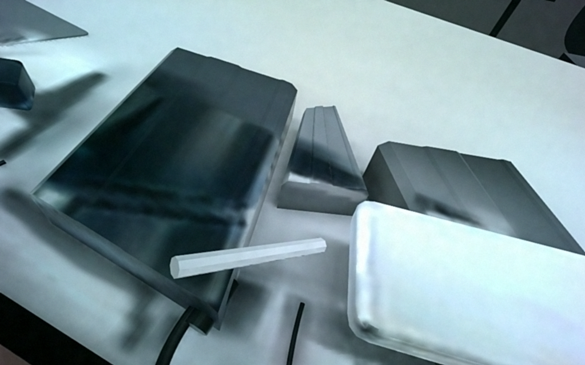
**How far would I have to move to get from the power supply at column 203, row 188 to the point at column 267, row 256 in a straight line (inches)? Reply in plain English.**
That's roughly 3.7 in.

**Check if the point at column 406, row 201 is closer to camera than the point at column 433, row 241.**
no

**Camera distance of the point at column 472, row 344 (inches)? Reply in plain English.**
About 6.1 in.

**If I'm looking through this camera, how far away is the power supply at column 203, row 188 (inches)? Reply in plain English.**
Roughly 9.0 in.

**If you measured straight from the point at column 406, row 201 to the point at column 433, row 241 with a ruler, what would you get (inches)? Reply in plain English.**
Just about 2.3 in.

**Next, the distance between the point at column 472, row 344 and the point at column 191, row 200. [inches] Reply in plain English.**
7.3 in or so.

